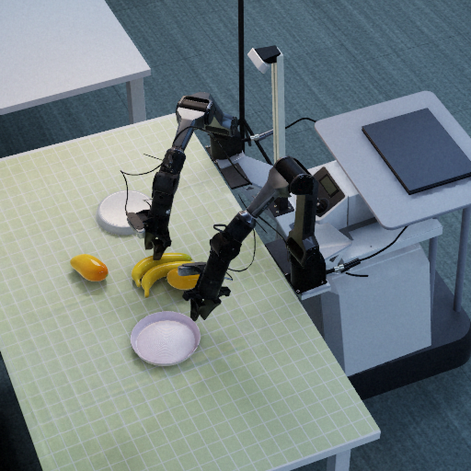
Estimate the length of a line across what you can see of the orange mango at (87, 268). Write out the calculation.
Real size ≈ 6.4 cm
Edge pixels: (81, 275), (97, 258)
Size in pixels = sqrt((97 - 81)^2 + (275 - 258)^2) = 23 px
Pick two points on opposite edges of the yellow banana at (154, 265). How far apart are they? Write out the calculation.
Real size ≈ 15.8 cm
Edge pixels: (132, 277), (180, 253)
Size in pixels = sqrt((180 - 132)^2 + (277 - 253)^2) = 54 px
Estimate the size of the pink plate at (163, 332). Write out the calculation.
Real size ≈ 18.5 cm
Edge pixels: (130, 338), (200, 338)
Size in pixels = 200 - 130 = 70 px
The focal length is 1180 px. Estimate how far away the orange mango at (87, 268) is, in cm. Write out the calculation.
Distance from the camera = focal length * real size / size in pixels = 1180 * 6.4 / 23 = 328.3 cm
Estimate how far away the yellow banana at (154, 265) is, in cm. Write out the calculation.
Distance from the camera = focal length * real size / size in pixels = 1180 * 15.8 / 54 = 345.3 cm
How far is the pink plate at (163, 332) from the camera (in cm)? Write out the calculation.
Distance from the camera = focal length * real size / size in pixels = 1180 * 18.5 / 70 = 311.9 cm
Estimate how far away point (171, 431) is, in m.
2.921
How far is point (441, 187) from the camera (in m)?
3.478
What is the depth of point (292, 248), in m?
3.202
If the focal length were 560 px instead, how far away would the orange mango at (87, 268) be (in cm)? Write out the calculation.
Distance from the camera = focal length * real size / size in pixels = 560 * 6.4 / 23 = 155.8 cm
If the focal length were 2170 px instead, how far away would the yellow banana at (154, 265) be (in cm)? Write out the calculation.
Distance from the camera = focal length * real size / size in pixels = 2170 * 15.8 / 54 = 634.9 cm
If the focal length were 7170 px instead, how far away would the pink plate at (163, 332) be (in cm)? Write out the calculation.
Distance from the camera = focal length * real size / size in pixels = 7170 * 18.5 / 70 = 1894.9 cm
